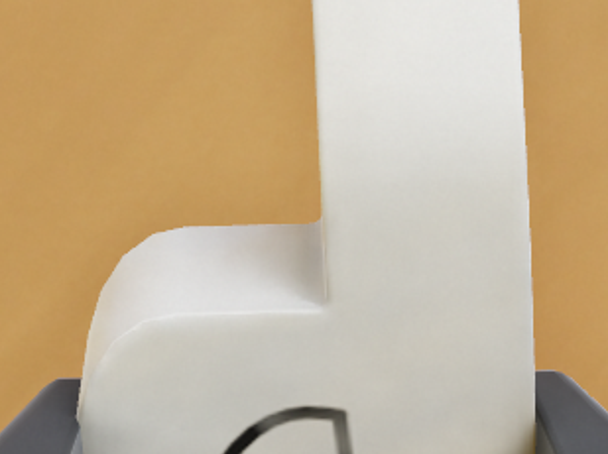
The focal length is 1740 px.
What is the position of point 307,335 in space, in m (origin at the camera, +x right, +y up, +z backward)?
(0.000, -0.006, -0.101)

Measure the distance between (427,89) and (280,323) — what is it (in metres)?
0.017

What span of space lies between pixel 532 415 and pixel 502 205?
0.015m

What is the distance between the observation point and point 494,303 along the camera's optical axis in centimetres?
10.0

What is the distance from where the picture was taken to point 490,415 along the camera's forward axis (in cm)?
10.4

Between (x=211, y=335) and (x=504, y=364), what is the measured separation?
1.7 centimetres

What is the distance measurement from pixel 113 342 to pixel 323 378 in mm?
12

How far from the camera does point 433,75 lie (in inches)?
3.59

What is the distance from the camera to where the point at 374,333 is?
0.101 metres

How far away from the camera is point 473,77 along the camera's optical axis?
0.091 meters

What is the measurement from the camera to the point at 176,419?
104 mm

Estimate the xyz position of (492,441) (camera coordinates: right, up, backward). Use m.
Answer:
(0.011, -0.013, -0.105)

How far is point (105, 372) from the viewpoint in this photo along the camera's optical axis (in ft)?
0.334

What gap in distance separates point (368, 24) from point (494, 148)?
10 mm

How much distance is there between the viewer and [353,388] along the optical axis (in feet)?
0.337

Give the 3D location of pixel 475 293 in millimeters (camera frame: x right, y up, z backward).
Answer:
(10, -4, -99)

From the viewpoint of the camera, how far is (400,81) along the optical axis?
0.091m
